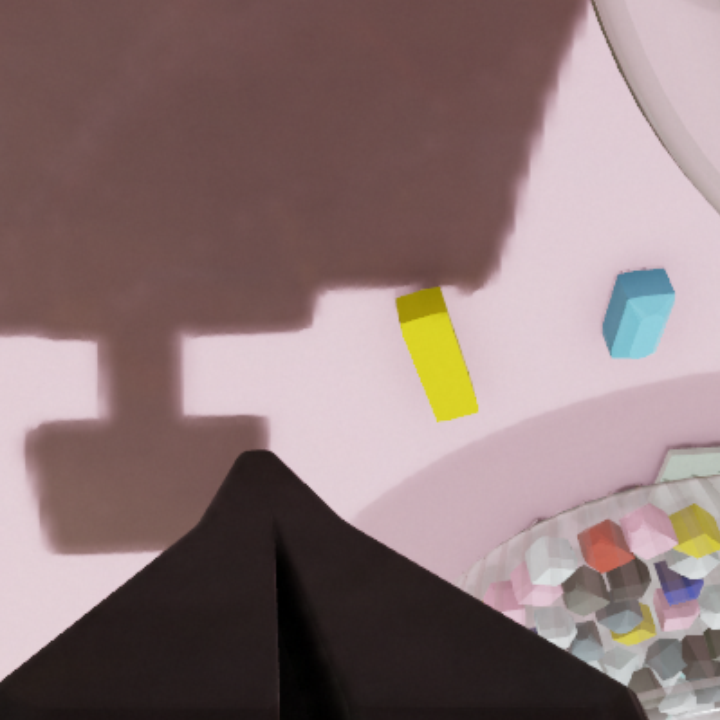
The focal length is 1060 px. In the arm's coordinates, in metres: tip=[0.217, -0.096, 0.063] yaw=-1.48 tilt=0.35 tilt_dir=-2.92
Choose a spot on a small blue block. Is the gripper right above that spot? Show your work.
Small blue block: at (652, 305)
Going straight down, the gripper lands at: (235, 268)
Offset right in the picture ~ 0.066 m
Offset up in the picture ~ -0.004 m
Picture right, in the arm's axes = (cos(yaw), sin(yaw)) = (cos(-1.48), sin(-1.48)) = (0.091, -0.996)
Picture up, in the arm's axes = (-sin(yaw), cos(yaw)) = (0.996, 0.091)
Move = offset right * picture right + offset up * picture up = 0.066 * (0.091, -0.996) + (-0.004) * (0.996, 0.091) = (0.002, -0.066) m
Target = tip + move = (0.217, -0.096) + (0.002, -0.066) = (0.219, -0.162) m
Length of the move = sqrt(0.002**2 + (-0.066)**2) = 0.066 m
Lined up (within 0.02 m)? 0.066 >= 0.02, so no
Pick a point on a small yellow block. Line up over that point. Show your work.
Small yellow block: at (444, 349)
Going straight down, the gripper lands at: (235, 268)
Offset right in the picture ~ 0.035 m
Offset up in the picture ~ -0.013 m
Picture right, in the arm's axes = (cos(yaw), sin(yaw)) = (cos(-1.48), sin(-1.48)) = (0.091, -0.996)
Picture up, in the arm's axes = (-sin(yaw), cos(yaw)) = (0.996, 0.091)
Move = offset right * picture right + offset up * picture up = 0.035 * (0.091, -0.996) + (-0.013) * (0.996, 0.091) = (-0.010, -0.036) m
Target = tip + move = (0.217, -0.096) + (-0.010, -0.036) = (0.207, -0.132) m
Length of the move = sqrt((-0.010)**2 + (-0.036)**2) = 0.037 m
Lined up already (within 0.02 m)? 0.037 >= 0.02, so no
